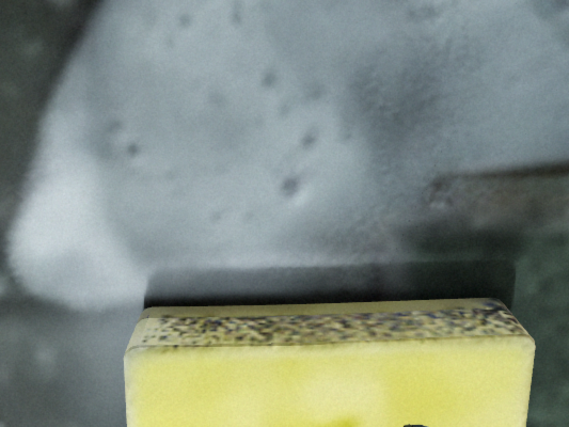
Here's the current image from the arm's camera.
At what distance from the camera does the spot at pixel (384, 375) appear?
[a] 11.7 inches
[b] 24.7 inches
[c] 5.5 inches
c
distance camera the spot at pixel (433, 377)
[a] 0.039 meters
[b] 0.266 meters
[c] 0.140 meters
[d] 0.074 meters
c
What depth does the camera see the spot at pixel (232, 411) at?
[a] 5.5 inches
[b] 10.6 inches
a
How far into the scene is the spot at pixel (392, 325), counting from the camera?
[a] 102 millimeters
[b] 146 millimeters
b
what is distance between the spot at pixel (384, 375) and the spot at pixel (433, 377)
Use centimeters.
1.0 centimeters
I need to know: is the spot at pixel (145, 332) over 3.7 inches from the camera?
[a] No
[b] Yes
b
